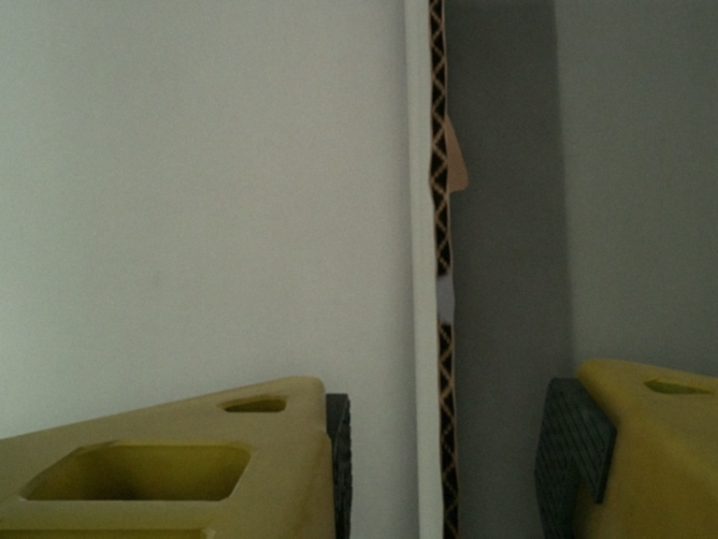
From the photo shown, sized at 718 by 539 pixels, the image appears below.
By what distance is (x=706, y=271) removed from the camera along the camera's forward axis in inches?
4.43

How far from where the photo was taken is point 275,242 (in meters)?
0.12

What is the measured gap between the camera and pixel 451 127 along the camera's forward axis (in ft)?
0.25

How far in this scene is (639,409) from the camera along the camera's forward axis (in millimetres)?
55

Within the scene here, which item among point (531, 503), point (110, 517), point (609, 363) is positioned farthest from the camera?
point (531, 503)

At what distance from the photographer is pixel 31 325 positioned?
11.2 cm

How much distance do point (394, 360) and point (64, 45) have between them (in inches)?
2.59

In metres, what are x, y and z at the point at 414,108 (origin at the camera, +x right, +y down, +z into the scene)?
(0.007, -0.020, 0.100)

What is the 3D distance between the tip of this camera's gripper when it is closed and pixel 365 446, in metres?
0.04

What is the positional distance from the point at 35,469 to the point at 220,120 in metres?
0.08

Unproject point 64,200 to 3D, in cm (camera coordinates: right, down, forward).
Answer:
(-4.1, -1.0, 11.5)

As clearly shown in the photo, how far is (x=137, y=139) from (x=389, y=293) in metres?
0.04

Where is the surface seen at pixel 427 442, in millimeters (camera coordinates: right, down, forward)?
(7, 18, 88)

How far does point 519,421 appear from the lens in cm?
10.9

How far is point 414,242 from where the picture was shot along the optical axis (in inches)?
4.12

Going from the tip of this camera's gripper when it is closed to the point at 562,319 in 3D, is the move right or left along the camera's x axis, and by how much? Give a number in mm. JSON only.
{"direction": "right", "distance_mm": 19}

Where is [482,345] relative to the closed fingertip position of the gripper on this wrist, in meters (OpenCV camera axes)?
(0.008, -0.004, 0.034)

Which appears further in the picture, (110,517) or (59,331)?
(59,331)

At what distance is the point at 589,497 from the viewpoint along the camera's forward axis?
65 mm

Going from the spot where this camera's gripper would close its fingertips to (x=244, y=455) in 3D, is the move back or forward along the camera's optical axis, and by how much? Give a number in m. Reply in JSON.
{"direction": "back", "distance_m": 0.026}

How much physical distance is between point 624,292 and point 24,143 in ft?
0.28

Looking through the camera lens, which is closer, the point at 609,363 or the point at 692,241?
the point at 609,363

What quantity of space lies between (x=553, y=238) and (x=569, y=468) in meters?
0.05

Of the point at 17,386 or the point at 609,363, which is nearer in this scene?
the point at 609,363

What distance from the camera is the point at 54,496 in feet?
0.15

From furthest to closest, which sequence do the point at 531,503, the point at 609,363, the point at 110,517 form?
the point at 531,503 → the point at 609,363 → the point at 110,517
